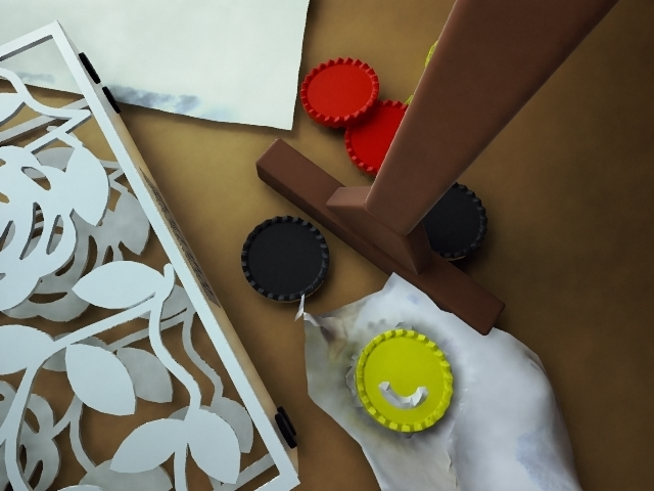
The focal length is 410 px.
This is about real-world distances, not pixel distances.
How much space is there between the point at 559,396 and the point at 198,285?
13.1 cm

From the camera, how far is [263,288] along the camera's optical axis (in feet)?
0.48

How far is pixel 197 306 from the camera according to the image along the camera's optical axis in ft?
0.36

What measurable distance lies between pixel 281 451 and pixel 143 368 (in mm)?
62

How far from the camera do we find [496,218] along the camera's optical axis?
0.17m

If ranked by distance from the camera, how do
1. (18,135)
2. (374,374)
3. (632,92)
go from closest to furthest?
(374,374), (18,135), (632,92)

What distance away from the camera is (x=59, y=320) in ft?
0.46

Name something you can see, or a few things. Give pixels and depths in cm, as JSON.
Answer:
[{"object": "red disc", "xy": [334, 102], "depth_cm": 16.5}, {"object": "black disc", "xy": [295, 248], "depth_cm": 15.2}, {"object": "yellow disc", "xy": [413, 361], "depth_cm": 13.8}]

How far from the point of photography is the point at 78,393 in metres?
0.11

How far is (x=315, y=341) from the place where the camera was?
121 mm

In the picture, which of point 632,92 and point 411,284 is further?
point 632,92

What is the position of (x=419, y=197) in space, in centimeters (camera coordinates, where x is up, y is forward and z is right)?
(1.2, 10.0, 2.2)

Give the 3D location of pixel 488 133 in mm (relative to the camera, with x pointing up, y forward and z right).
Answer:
(19, 69, 27)

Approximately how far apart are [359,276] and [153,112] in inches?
4.16

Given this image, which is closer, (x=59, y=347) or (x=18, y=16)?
(x=59, y=347)

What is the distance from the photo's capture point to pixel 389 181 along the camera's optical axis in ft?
0.34

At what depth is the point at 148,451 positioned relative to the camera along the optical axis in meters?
0.10

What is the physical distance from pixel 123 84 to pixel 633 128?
8.56 inches
